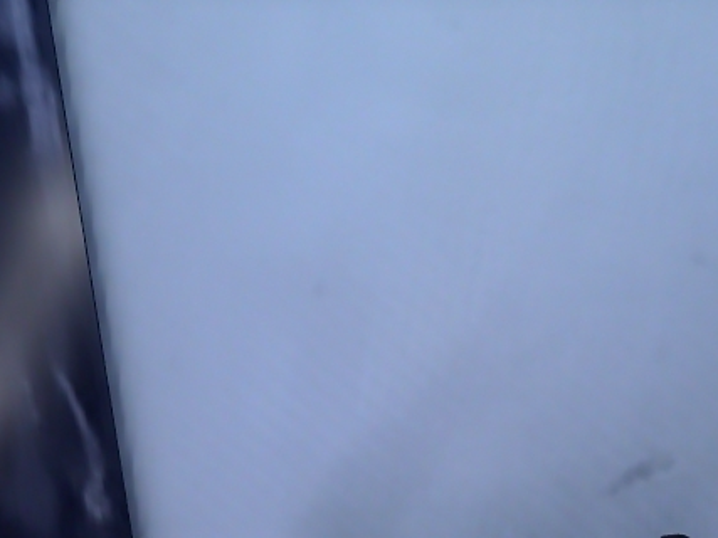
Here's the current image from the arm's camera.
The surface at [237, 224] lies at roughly 119mm from the camera.
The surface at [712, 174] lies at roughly 113mm from the camera.
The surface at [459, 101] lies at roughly 114mm from the camera.
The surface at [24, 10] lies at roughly 115mm from the camera.
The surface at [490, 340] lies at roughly 118mm from the camera.
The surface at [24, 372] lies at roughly 122mm from the camera.
